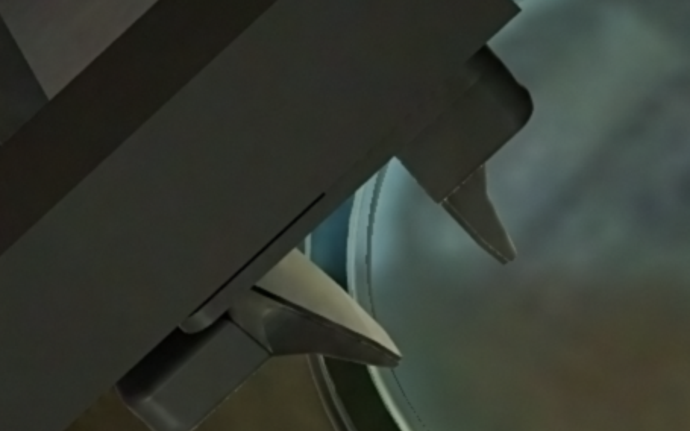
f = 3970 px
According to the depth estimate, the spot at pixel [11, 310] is 516 mm from the camera.
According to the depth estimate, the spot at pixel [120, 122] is 515 mm from the camera.
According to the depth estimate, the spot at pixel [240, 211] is 519 mm from the camera.
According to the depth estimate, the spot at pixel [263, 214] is 520 mm from the camera.
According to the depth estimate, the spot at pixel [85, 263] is 516 mm from the camera.
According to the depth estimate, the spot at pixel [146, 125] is 511 mm from the camera.
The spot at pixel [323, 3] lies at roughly 511 mm from the camera.
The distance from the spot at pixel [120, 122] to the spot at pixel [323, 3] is 31 mm.
